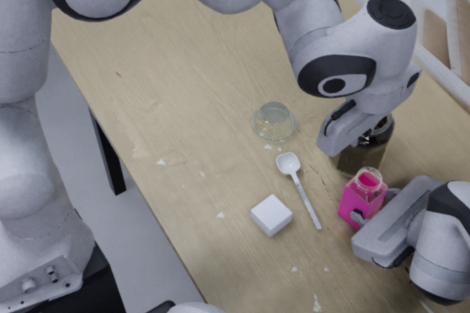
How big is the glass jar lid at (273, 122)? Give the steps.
Real span ≈ 8.5 cm
Edge pixels: (259, 108), (288, 137)
Span in pixels = √((288 - 259)² + (137 - 108)²) = 41 px
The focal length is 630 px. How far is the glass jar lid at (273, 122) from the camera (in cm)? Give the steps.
Distance = focal length · real span / span in pixels = 630 · 8.5 / 41 = 130.6 cm
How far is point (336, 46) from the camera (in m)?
0.864
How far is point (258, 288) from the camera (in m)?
1.108
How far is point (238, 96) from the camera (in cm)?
136.9
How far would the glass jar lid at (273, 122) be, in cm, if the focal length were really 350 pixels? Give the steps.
Distance = focal length · real span / span in pixels = 350 · 8.5 / 41 = 72.6 cm
